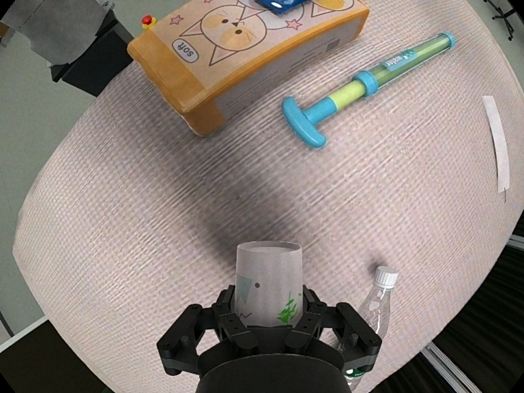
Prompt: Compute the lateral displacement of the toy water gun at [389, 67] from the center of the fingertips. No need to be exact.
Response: That's 16 centimeters right.

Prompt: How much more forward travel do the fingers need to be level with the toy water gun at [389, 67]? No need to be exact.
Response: Roughly 4 centimeters ahead of the tips.

